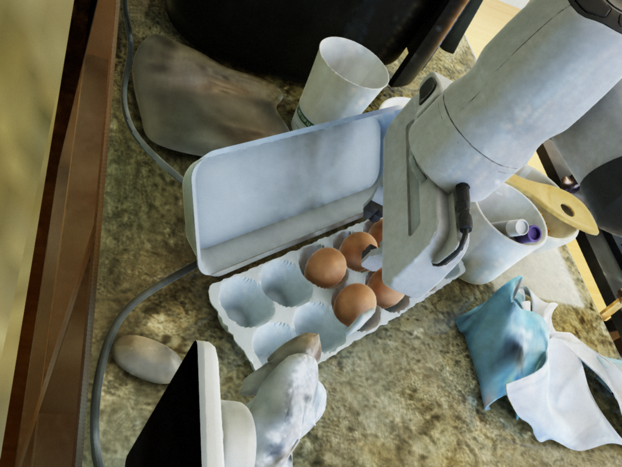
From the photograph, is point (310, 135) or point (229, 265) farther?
point (310, 135)

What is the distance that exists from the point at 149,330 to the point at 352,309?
17.6 cm

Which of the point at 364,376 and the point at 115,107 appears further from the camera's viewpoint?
the point at 115,107

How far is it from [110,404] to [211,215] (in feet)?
0.590

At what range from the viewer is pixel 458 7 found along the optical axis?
0.798m

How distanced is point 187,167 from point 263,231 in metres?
0.116

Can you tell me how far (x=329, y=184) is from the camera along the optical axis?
0.684 meters

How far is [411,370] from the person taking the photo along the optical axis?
62.8 cm

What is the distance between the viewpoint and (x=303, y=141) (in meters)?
0.639

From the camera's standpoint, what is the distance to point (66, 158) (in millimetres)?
1546

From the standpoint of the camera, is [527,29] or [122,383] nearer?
[527,29]

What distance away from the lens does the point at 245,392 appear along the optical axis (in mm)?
487

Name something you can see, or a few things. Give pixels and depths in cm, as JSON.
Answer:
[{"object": "egg carton", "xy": [250, 215], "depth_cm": 60.9}, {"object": "wooden spatula", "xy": [580, 219], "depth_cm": 81.3}]

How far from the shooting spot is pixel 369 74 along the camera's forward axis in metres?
0.769

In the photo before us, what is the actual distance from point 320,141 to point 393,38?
25.0 cm

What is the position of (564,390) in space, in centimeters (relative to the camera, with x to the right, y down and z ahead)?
(26.4, 16.3, 68.3)

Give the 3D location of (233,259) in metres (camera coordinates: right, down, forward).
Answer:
(-0.068, 0.022, 0.578)

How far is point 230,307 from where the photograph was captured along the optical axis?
57.9 cm
